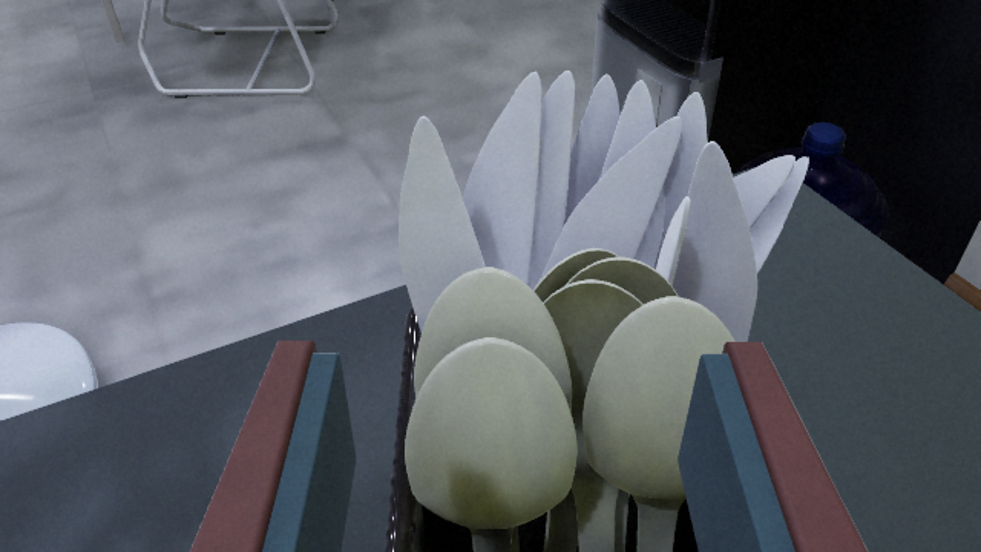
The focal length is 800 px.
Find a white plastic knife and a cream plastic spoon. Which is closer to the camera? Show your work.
White plastic knife: at (439, 235), depth ≈ 19.1 cm
Cream plastic spoon: at (511, 450), depth ≈ 14.4 cm
Compare the depths: 14.4 < 19.1
Closer to the camera: cream plastic spoon
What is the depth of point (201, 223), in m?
1.92
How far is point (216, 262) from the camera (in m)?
1.81
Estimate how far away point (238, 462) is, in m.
0.08
